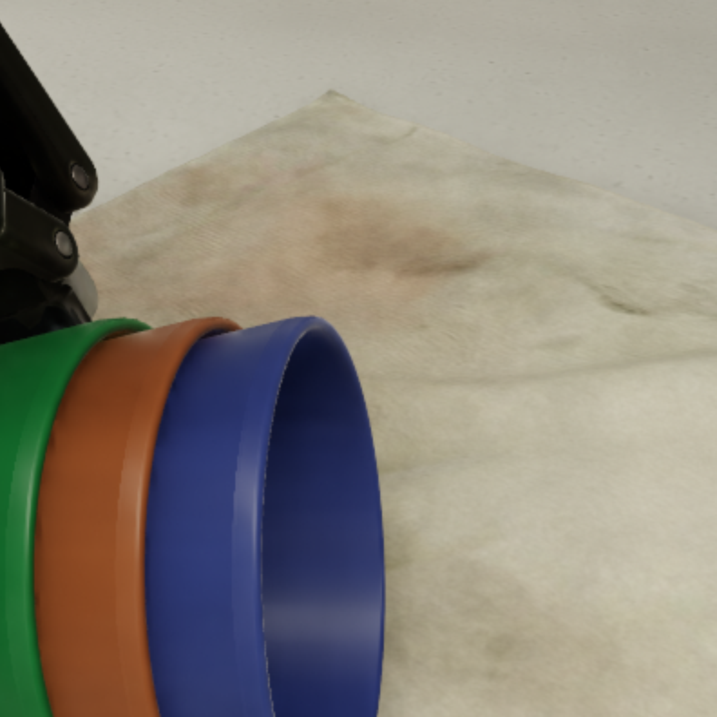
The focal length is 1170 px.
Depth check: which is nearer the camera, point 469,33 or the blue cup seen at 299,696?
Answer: The blue cup seen at 299,696
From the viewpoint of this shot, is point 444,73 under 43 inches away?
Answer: Yep
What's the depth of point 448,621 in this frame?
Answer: ~8.9 inches
